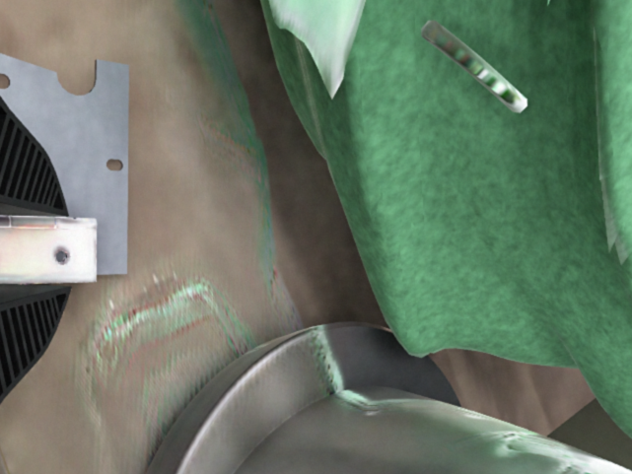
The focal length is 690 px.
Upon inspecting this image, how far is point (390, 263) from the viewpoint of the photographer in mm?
209

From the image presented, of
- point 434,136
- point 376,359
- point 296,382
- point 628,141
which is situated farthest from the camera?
point 376,359

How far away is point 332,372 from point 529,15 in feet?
0.441

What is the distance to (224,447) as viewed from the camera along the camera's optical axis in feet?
0.695

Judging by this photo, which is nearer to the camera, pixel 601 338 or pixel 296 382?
pixel 601 338

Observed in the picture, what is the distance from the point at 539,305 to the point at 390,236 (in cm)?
5.5

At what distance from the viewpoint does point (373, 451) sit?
19.7cm

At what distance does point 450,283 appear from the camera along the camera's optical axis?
0.218 m

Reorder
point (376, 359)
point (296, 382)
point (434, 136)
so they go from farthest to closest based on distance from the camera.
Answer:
1. point (376, 359)
2. point (296, 382)
3. point (434, 136)

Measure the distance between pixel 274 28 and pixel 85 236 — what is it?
8.1cm

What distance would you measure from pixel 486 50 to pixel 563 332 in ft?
0.326

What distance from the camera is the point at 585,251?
19.1 cm

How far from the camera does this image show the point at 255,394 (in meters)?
0.219

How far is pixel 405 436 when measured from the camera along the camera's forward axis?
7.91 inches

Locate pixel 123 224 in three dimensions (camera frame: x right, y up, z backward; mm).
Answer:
(-62, 4, -222)

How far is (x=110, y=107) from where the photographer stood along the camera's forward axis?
8.67 inches

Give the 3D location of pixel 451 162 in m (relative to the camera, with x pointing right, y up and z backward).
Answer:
(0.036, 0.020, -0.187)

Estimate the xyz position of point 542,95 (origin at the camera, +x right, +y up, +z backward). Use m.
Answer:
(0.055, 0.035, -0.169)

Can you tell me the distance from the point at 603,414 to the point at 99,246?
297mm

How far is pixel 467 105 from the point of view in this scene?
6.87 inches

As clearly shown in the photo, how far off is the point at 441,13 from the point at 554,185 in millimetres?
56

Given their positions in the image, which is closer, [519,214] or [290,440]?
[519,214]

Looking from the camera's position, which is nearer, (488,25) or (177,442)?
(488,25)
